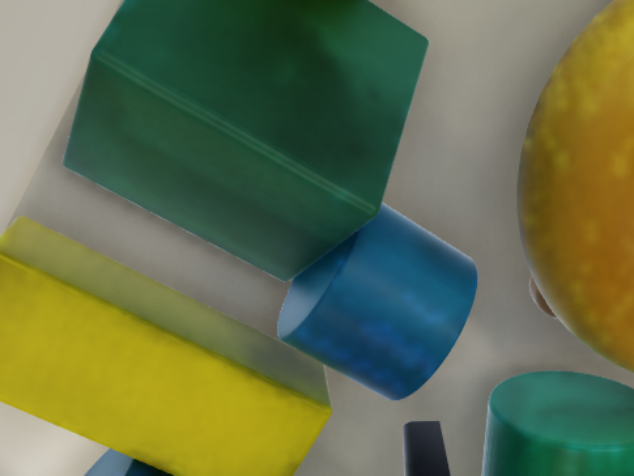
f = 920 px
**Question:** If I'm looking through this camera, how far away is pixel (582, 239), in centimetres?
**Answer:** approx. 14cm

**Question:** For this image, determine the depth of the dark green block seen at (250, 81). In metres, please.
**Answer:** approx. 0.13m

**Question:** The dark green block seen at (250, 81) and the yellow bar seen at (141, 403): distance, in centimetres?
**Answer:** approx. 6cm

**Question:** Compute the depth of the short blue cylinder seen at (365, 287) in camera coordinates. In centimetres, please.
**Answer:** approx. 14cm

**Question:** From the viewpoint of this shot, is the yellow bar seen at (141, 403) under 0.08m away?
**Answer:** no

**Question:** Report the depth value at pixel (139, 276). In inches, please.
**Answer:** approx. 6in

